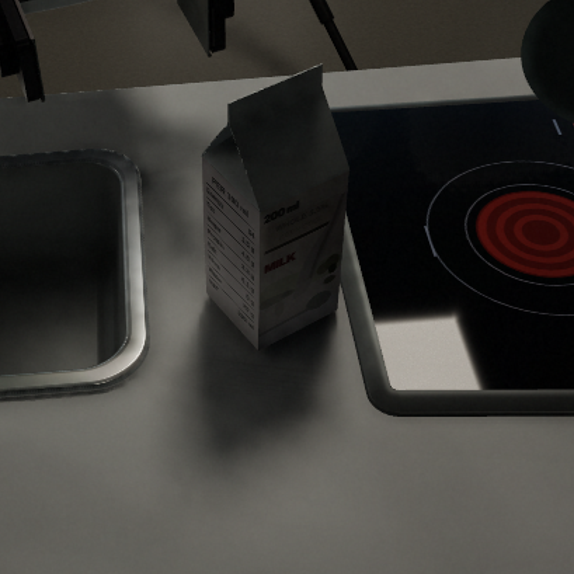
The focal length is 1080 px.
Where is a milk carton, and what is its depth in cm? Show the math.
Location: (287, 131)
Edge pixels: (203, 209), (346, 205)
Size in pixels = sqrt((346 - 203)^2 + (209 - 205)^2) = 143 px
True size ≈ 5.2 cm
Distance from the camera = focal length * true size / size in pixels = 1080 * 5.2 / 143 = 39.3 cm
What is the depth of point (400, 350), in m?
0.399
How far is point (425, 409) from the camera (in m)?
0.382
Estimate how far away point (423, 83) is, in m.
0.529
